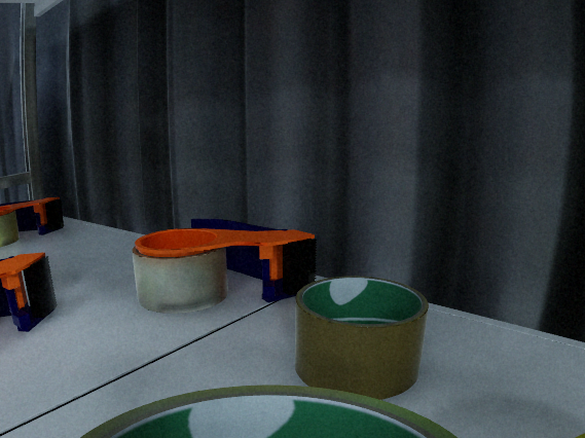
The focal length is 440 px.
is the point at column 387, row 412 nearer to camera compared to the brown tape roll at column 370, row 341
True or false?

True.

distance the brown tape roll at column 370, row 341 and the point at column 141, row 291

Roughly 22.7cm.

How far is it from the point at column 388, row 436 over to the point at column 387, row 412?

Roughly 0.6cm.

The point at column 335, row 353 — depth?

Roughly 24.2cm.

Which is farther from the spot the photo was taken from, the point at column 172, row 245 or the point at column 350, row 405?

The point at column 172, row 245.

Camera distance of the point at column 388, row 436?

Roughly 9.6cm.

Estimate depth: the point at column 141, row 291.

Roughly 37.6cm.

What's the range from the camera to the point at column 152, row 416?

Roughly 9.5cm.

